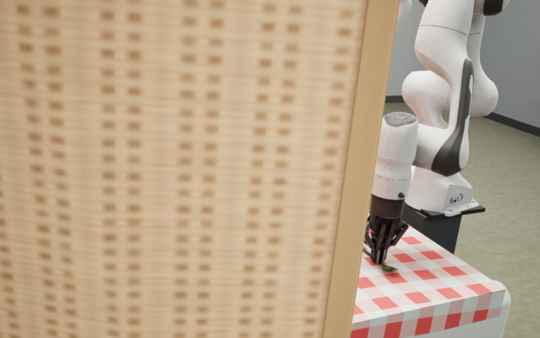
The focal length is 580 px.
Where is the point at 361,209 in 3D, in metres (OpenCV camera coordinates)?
(0.096, 0.042, 0.609)

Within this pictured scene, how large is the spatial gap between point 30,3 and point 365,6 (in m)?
0.302

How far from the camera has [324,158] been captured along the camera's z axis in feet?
1.955

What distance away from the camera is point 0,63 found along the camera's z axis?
538 mm

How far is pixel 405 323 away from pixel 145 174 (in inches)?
31.17

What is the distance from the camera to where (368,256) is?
1.387m

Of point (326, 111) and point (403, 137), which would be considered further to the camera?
point (403, 137)

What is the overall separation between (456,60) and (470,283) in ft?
1.621

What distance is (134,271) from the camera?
0.614 meters

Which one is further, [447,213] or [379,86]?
[447,213]

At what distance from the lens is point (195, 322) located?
2.114 feet

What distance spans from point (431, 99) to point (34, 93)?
1.241m

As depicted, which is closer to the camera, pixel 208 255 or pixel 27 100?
pixel 27 100

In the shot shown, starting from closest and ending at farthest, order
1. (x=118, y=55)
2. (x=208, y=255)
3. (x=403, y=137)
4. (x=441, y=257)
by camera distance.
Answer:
(x=118, y=55)
(x=208, y=255)
(x=403, y=137)
(x=441, y=257)

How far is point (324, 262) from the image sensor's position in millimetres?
638

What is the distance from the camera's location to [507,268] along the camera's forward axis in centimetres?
296.2

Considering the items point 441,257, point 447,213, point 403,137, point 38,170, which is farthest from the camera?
point 447,213

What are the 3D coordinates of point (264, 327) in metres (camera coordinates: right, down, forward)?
(-0.006, 0.179, 0.658)

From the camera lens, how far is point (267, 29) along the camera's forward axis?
1.785 ft

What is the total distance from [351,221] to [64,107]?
30.8 centimetres

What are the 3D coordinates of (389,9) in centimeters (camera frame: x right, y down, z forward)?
(11.2, -14.8, 54.2)

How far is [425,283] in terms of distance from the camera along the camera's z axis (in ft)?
4.230

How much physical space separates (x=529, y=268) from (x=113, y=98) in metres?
2.898
